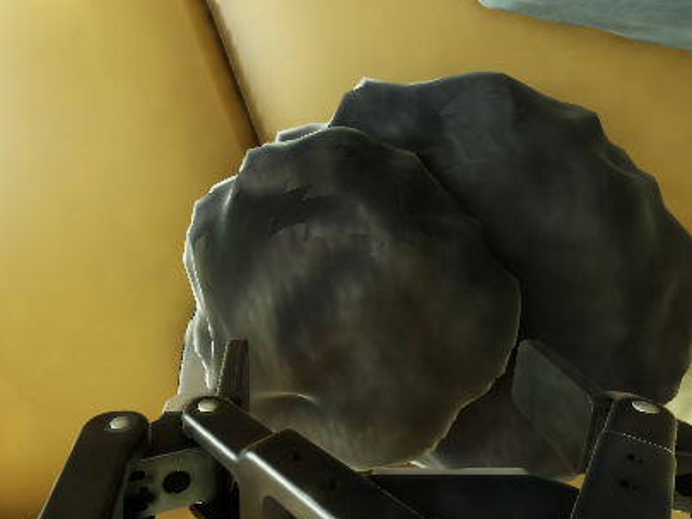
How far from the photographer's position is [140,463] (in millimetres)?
94

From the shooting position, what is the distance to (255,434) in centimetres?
9.6

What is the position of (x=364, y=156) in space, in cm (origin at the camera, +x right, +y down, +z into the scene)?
(0.5, -4.3, 20.2)

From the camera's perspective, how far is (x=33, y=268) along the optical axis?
0.34 metres

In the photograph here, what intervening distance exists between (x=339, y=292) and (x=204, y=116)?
0.21 meters

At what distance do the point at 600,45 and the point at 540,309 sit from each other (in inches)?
7.51

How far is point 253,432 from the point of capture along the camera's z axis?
0.10 meters

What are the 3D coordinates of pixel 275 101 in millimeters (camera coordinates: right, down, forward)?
(-53, -113, 340)

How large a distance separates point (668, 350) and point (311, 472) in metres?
0.24

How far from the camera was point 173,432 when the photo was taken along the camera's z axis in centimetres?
10.3

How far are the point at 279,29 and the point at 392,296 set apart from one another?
22.7cm

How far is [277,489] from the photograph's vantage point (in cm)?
8.1

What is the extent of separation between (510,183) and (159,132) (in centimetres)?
23.1

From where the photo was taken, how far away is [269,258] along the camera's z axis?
0.611 ft

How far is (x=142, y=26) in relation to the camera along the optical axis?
11.80 inches

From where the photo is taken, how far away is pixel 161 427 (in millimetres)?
104

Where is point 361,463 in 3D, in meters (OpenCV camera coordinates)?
(0.004, 0.090, 0.213)
